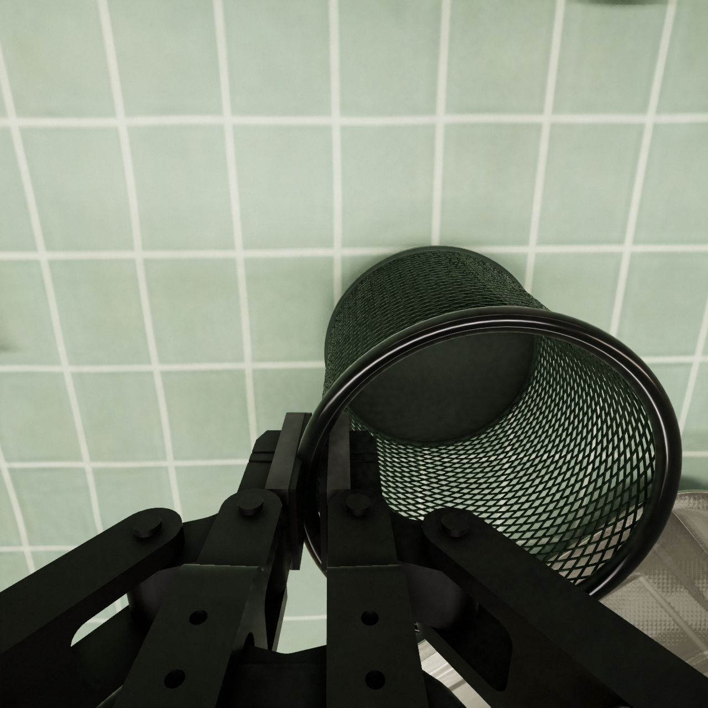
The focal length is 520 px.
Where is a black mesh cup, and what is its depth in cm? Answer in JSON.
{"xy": [456, 334], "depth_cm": 10.8}
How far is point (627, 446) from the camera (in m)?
0.139
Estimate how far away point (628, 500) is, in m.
0.137
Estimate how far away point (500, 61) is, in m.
0.183
